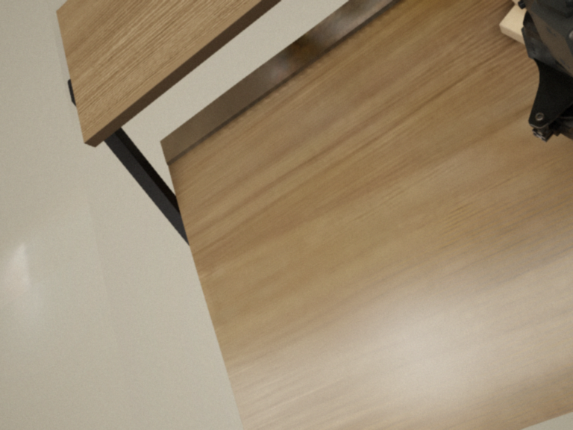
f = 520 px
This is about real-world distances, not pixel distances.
| pixel [145, 95]–pixel [491, 1] distance | 0.348m |
| 3D dist pixel [308, 104] to pixel [395, 46] | 0.110m |
| depth reading for pixel [491, 1] | 0.493m |
